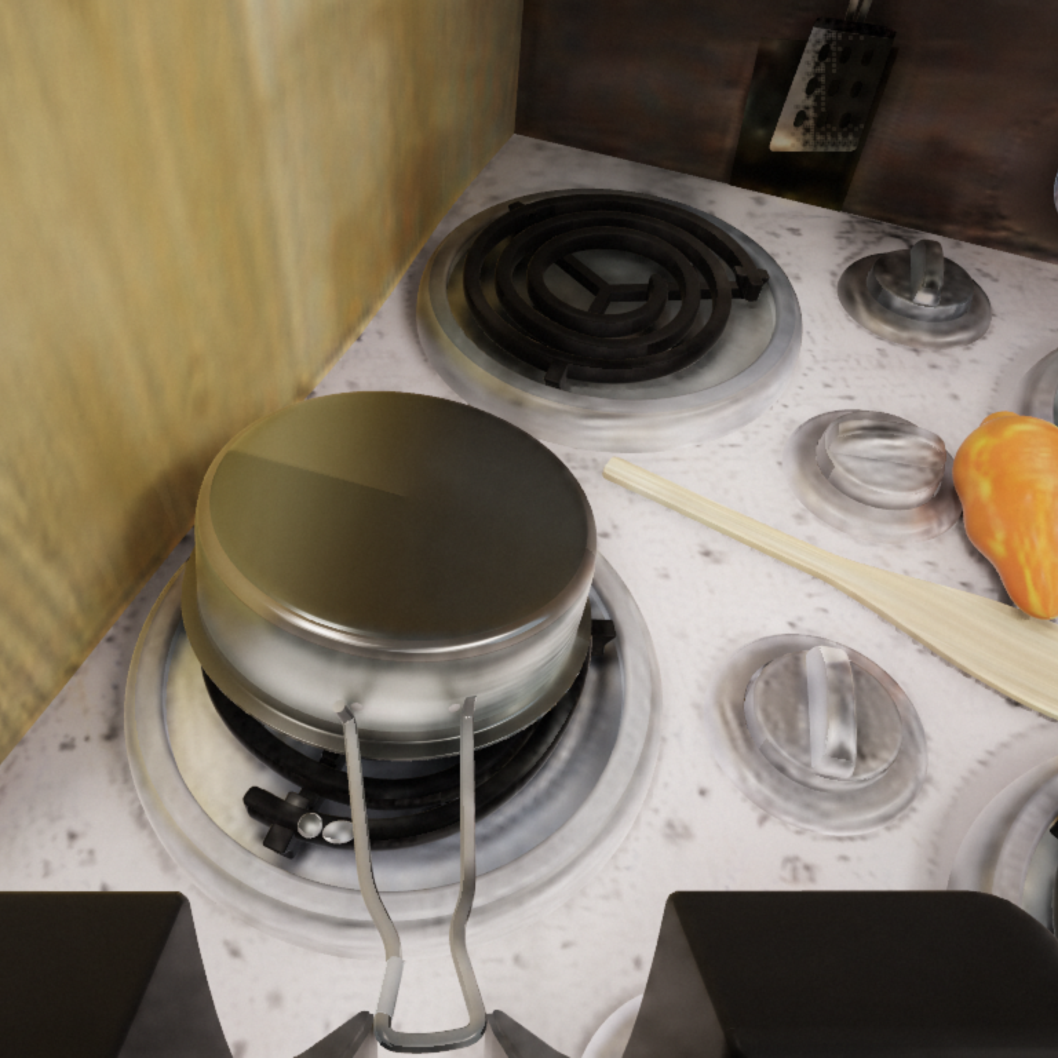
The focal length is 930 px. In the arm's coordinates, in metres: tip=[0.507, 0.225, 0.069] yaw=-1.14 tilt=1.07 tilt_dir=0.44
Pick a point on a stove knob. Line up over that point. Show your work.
Stove knob: pixel (821, 728)
Going straight down, the gripper lands: below the image
Error right in the image ~ 0.091 m
Error up in the image ~ 0.068 m
Image right, in the arm's axes = (cos(yaw), sin(yaw)) = (cos(-1.14), sin(-1.14)) = (0.418, -0.909)
Image up, in the arm's axes = (-sin(yaw), cos(yaw)) = (0.909, 0.418)
Move = error right * image right + error up * image up = 0.091 * (0.418, -0.909) + 0.068 * (0.909, 0.418) = (0.100, -0.054) m
Target = tip + move = (0.507, 0.225) + (0.100, -0.054) = (0.607, 0.171) m
Distance to move = sqrt(0.100**2 + (-0.054)**2) = 0.114 m
Lined up already (within 0.02 m)? 0.114 >= 0.02, so no
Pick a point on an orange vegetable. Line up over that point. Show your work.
Orange vegetable: pixel (1003, 467)
Going straight down, the gripper lands: below the image
Error right in the image ~ 0.155 m
Error up in the image ~ 0.141 m
Image right, in the arm's axes = (cos(yaw), sin(yaw)) = (cos(-1.14), sin(-1.14)) = (0.418, -0.909)
Image up, in the arm's axes = (-sin(yaw), cos(yaw)) = (0.909, 0.418)
Move = error right * image right + error up * image up = 0.155 * (0.418, -0.909) + 0.141 * (0.909, 0.418) = (0.193, -0.082) m
Target = tip + move = (0.507, 0.225) + (0.193, -0.082) = (0.700, 0.143) m
Distance to move = sqrt(0.193**2 + (-0.082)**2) = 0.210 m
Lined up already (within 0.02 m)? 0.210 >= 0.02, so no
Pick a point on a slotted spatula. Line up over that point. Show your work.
Slotted spatula: pixel (852, 35)
Going straight down, the gripper lands: below the image
Error right in the image ~ 0.143 m
Error up in the image ~ 0.304 m
Image right, in the arm's axes = (cos(yaw), sin(yaw)) = (cos(-1.14), sin(-1.14)) = (0.418, -0.909)
Image up, in the arm's axes = (-sin(yaw), cos(yaw)) = (0.909, 0.418)
Move = error right * image right + error up * image up = 0.143 * (0.418, -0.909) + 0.304 * (0.909, 0.418) = (0.336, -0.003) m
Target = tip + move = (0.507, 0.225) + (0.336, -0.003) = (0.843, 0.222) m
Distance to move = sqrt(0.336**2 + (-0.003)**2) = 0.336 m
Lined up already (within 0.02 m)? 0.336 >= 0.02, so no
